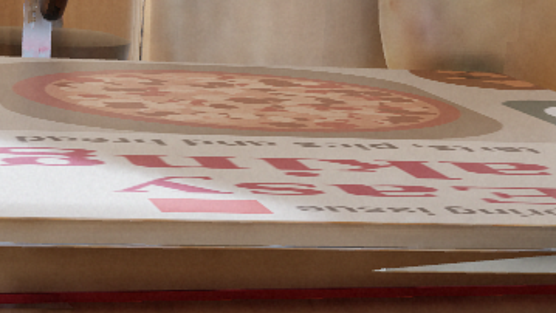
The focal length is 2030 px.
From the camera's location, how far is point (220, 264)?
44.9 cm

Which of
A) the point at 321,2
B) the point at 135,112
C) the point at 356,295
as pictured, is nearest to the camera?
the point at 356,295

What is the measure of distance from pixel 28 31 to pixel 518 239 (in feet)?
1.109

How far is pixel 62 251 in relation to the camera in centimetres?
43.7

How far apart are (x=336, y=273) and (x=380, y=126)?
9.8cm

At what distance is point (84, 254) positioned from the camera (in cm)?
43.8

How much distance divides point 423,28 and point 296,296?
27.7cm

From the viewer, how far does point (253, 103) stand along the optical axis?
0.582 metres

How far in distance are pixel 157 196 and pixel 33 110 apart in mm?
125

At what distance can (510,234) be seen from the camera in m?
0.416

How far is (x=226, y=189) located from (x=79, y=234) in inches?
1.92

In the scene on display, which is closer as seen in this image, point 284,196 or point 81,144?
point 284,196

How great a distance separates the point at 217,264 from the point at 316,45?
0.319 metres

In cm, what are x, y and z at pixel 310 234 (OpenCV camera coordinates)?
(0.7, 1.6, 40.6)

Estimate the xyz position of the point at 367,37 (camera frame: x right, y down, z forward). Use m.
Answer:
(0.034, -0.045, 0.766)

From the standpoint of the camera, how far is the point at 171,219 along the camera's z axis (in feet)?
1.303

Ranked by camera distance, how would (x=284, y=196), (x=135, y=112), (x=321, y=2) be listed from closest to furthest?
(x=284, y=196) → (x=135, y=112) → (x=321, y=2)

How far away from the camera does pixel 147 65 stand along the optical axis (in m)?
0.660

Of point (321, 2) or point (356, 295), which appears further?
point (321, 2)

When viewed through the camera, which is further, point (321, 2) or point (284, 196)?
point (321, 2)

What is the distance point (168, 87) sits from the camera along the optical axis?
60.6cm

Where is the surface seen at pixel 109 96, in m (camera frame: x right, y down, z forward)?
(-0.048, -0.017, 0.576)

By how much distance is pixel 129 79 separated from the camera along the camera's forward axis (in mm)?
619
